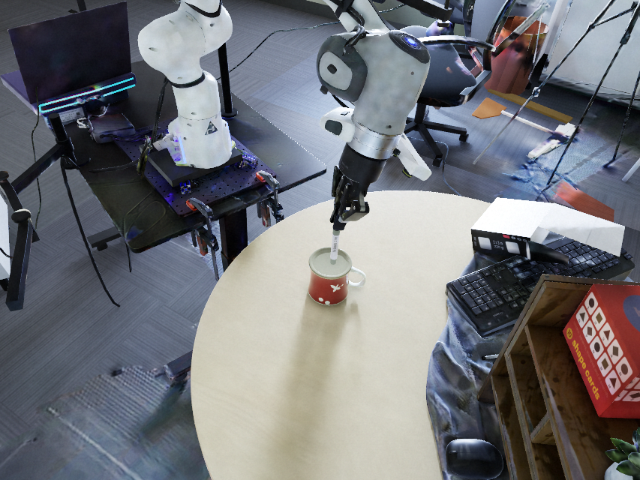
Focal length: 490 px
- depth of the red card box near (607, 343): 617 millimetres
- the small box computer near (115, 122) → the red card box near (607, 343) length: 1423 millimetres
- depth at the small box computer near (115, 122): 1501 millimetres
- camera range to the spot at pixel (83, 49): 1452 millimetres
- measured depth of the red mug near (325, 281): 1028 millimetres
